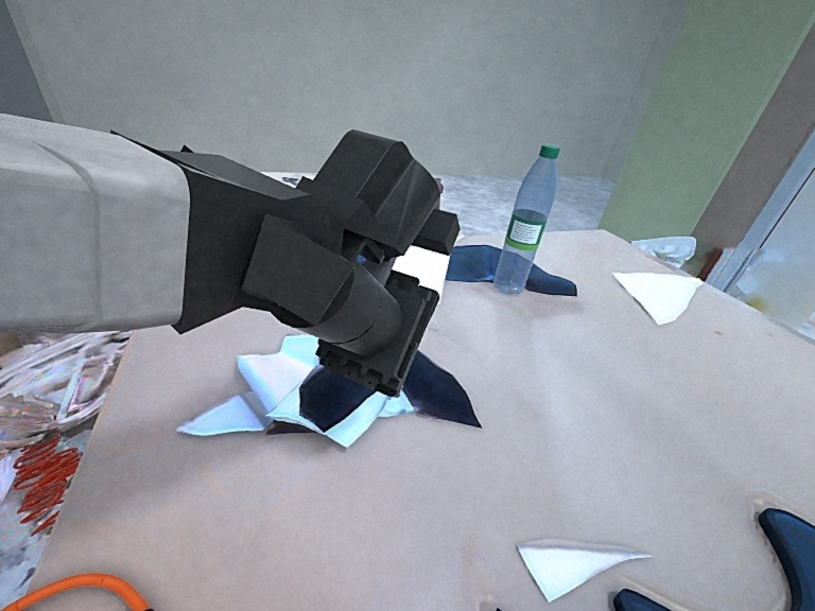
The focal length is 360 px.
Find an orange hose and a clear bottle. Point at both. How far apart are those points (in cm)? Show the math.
Orange hose: pixel (135, 598), depth: about 27.5 cm
Clear bottle: pixel (521, 256), depth: about 68.7 cm
Offset across the image: about 53.3 cm
Depth offset = 68.7 - 27.5 = 41.2 cm
Straight-line distance = sqrt(offset across the image^2 + depth offset^2) = sqrt(53.3^2 + 41.2^2) = 67.4 cm
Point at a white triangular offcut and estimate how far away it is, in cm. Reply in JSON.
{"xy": [676, 290], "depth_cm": 84.4}
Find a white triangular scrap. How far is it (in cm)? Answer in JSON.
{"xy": [553, 574], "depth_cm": 33.0}
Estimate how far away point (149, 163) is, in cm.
10.5
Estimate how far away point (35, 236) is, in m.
0.092
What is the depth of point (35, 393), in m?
1.294
